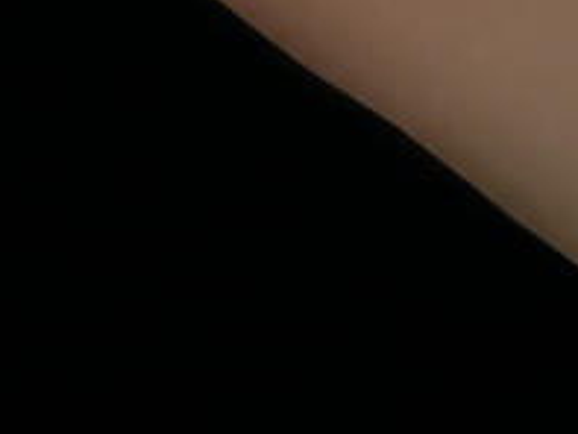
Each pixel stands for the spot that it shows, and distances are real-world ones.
Measured point to point, the spot at pixel (459, 186) and the spot at pixel (494, 329) are 2cm apart.
The distance between the camera and the spot at pixel (459, 186) comes out to 53cm.
In this image, the depth of the spot at pixel (327, 165) is roughly 53cm.
